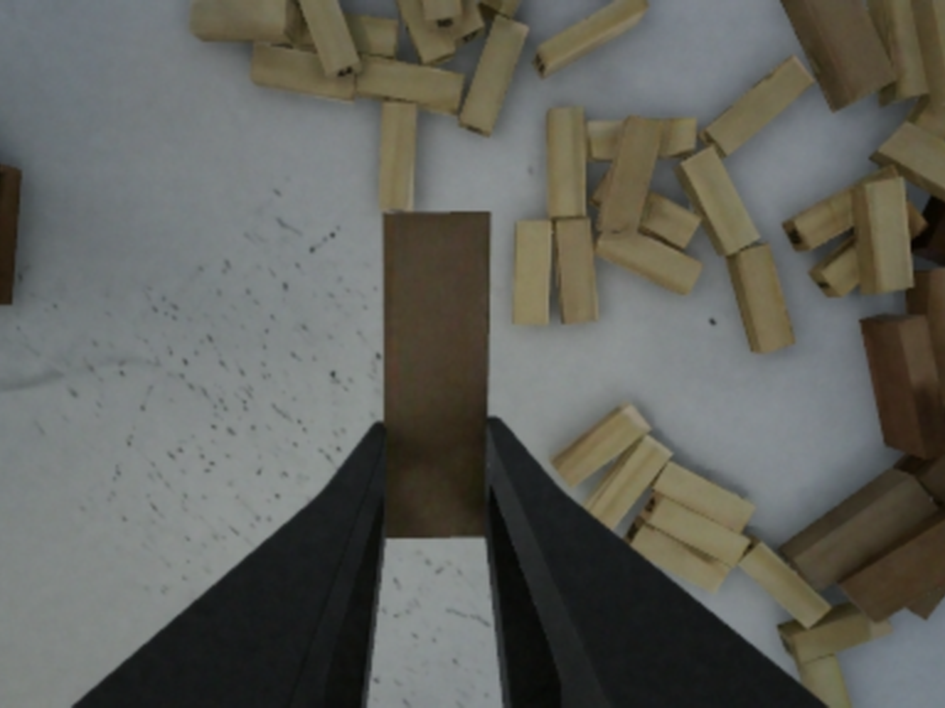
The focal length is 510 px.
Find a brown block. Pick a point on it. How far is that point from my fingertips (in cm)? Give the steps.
Where the fingertips would meet: at (435, 440), depth ≈ 11.5 cm
Brown block: at (436, 480), depth ≈ 10.9 cm
Ahead = object depth − fingertip depth = 10.9 − 11.5 = -0.6 cm
Right of the fingertips ≈ 0.0 cm
Down from the fingertips ≈ 0.8 cm
Distance = √(ahead² + right² + down²) = √((-0.6)² + 0.0² + 0.8²) = 1.0 cm
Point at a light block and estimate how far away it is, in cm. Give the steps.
Location: (754, 561)
Opposite edges: (745, 548), (819, 618)
Apparent span = √((819 − 745)² + (618 − 548)²) = 102 px
Actual span ≈ 5.3 cm
Depth = focal length × actual span ÷ apparent span = 510 × 5.3 ÷ 102 = 26.5 cm
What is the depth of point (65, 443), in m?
0.277
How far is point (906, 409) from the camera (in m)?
0.240
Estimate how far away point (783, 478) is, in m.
0.263
